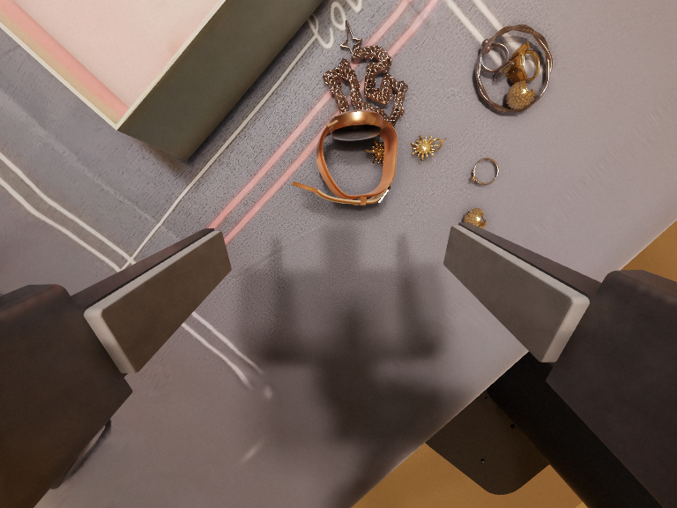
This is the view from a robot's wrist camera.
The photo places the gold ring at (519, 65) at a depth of 148 mm.
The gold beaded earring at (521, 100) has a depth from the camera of 151 mm.
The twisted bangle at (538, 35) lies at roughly 149 mm from the camera.
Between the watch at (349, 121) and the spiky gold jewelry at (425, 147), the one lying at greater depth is the spiky gold jewelry.
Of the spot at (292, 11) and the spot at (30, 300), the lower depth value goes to the spot at (30, 300).
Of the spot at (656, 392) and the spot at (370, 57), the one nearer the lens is the spot at (656, 392).
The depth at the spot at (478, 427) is 570 mm.
